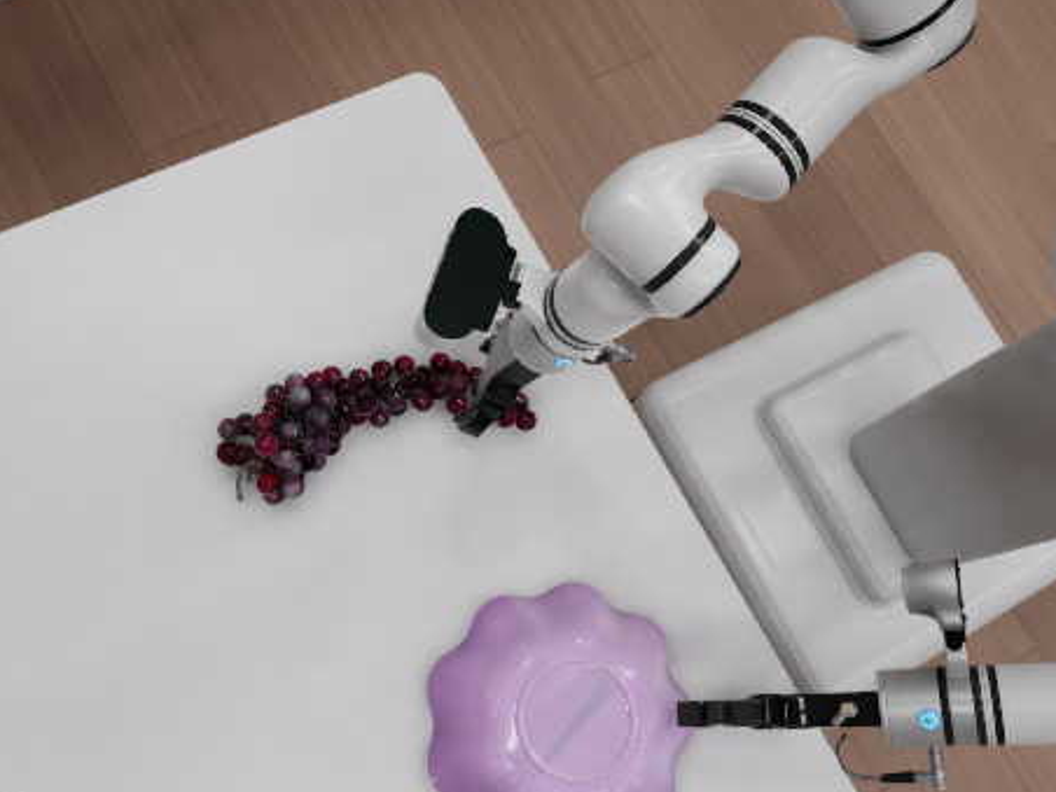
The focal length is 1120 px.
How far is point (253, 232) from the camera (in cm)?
98.1
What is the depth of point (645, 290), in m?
0.65
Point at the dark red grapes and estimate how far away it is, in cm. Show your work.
Pixel: (295, 454)
Opposite edges: (236, 467), (447, 355)
Size in pixels = √((447 − 236)² + (467 − 355)²) = 239 px
Physical size ≈ 19.7 cm
Distance = focal length × physical size ÷ size in pixels = 1120 × 19.7 ÷ 239 = 92.3 cm
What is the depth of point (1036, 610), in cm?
182.3
